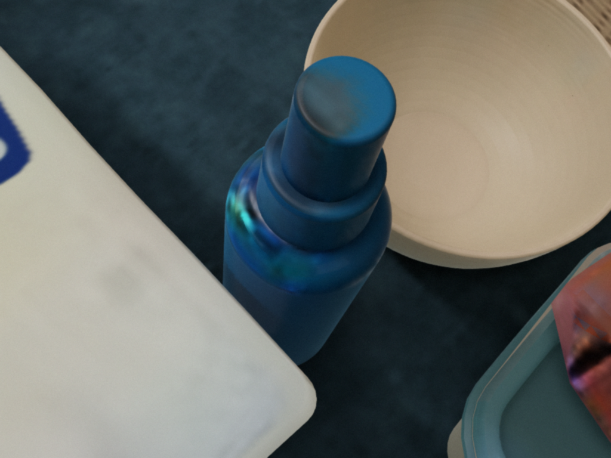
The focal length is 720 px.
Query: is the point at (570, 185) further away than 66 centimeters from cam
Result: no
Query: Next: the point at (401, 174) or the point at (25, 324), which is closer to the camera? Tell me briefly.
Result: the point at (25, 324)
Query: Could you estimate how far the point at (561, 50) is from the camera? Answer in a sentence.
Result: It's about 27.9 centimeters away.
